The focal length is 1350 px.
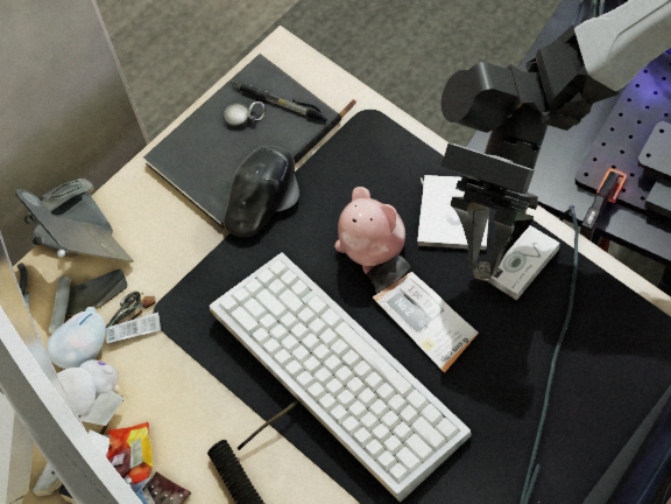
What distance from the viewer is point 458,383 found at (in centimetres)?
154.6

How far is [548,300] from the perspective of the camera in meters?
1.59

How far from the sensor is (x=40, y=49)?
5.506 feet

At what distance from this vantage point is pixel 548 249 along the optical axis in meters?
1.60

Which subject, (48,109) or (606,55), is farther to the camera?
(48,109)

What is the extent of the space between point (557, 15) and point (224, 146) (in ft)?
1.62

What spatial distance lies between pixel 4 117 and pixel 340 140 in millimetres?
425

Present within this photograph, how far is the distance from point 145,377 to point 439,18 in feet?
4.56

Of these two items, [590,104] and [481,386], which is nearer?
[590,104]

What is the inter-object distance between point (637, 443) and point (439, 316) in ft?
0.89

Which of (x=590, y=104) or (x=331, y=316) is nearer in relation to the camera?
(x=590, y=104)

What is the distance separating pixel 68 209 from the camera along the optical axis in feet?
5.56

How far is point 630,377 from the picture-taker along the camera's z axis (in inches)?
60.22

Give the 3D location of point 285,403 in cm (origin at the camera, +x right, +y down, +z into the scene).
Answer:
(-5.7, 17.4, 155.3)

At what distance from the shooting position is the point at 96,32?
1.74 metres

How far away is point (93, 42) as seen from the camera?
5.743ft

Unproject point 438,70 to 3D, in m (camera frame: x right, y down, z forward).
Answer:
(0.206, -0.362, 2.689)
